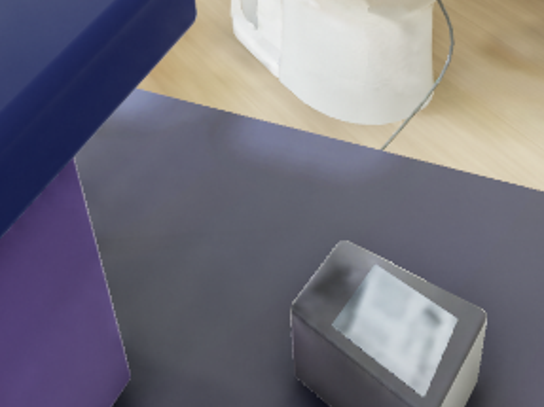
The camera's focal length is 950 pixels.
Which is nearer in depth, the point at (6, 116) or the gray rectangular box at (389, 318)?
The point at (6, 116).
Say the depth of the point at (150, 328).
358 millimeters.
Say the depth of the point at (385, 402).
295 millimeters.
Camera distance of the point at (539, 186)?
1446 millimeters.
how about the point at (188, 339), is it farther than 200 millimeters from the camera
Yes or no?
Yes.
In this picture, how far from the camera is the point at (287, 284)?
372 millimeters.
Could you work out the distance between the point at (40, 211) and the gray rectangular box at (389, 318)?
120 millimeters.
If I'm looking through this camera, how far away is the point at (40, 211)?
250 millimeters.
